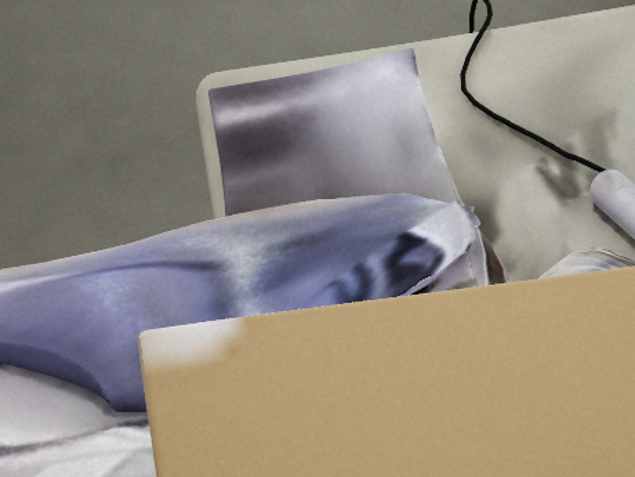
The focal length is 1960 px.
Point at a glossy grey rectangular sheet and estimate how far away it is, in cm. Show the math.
Pixel: (369, 109)
Endpoints: (219, 157), (433, 127)
Apparent size = √((433 - 219)² + (157 - 127)²) = 216 px
True size ≈ 17.4 cm
Depth = focal length · true size / apparent size = 1960 · 17.4 / 216 = 157.9 cm
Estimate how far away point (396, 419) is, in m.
0.826
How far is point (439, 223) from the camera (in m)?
1.418
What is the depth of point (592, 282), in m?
0.864
